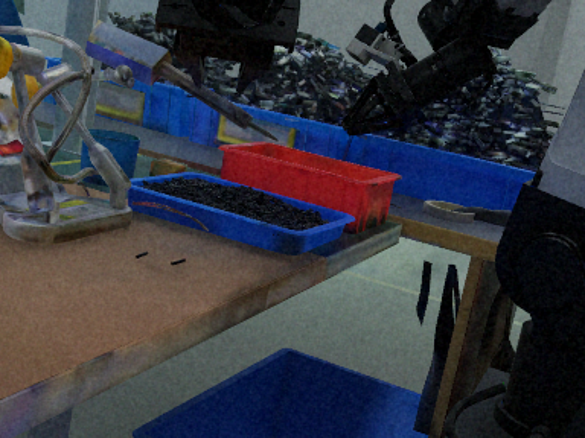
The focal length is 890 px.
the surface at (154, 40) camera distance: 153 cm.
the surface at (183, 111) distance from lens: 144 cm.
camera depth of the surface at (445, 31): 118 cm.
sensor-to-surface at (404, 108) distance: 115 cm.
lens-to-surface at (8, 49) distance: 73 cm.
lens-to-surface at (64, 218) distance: 78 cm.
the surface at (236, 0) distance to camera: 60 cm.
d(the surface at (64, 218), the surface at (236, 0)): 29 cm.
